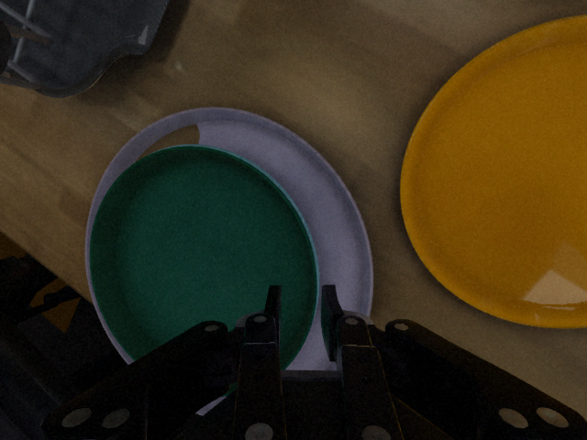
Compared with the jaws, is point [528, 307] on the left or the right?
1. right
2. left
1.
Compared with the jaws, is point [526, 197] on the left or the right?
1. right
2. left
1.
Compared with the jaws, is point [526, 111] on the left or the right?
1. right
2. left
1.
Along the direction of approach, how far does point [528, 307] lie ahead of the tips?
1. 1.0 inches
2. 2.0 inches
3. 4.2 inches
1.
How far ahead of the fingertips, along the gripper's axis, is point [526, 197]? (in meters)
0.030 meters
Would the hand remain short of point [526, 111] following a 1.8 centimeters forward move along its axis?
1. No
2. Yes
2.
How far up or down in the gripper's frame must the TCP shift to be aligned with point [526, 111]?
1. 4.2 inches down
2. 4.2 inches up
2.
